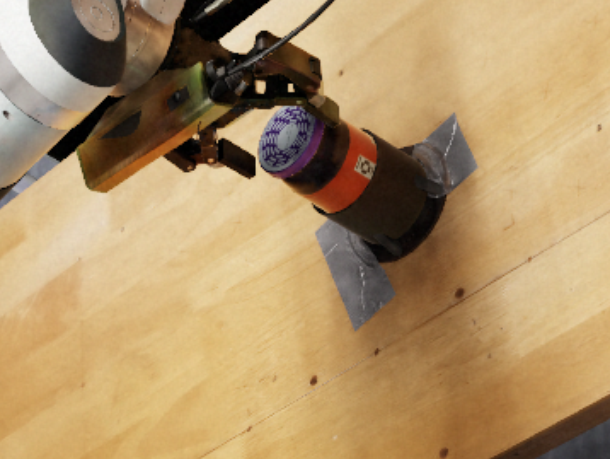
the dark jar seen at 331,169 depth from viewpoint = 1.49 meters
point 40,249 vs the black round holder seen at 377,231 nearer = the black round holder seen at 377,231
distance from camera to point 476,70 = 1.58 meters
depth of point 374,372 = 1.53 meters
